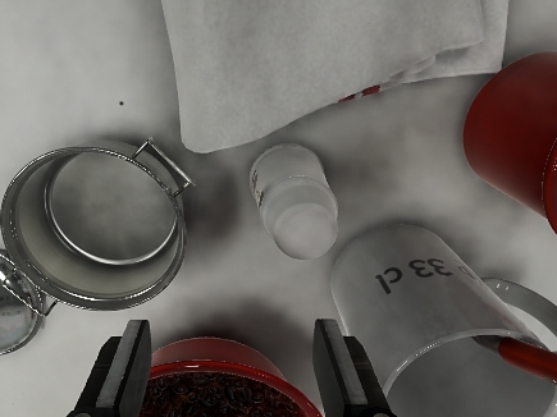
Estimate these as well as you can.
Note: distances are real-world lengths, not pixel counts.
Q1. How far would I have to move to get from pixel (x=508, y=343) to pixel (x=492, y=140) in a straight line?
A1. about 9.6 centimeters

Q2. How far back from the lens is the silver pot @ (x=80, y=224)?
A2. about 24.2 centimeters

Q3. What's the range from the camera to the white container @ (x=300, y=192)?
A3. about 18.4 centimeters

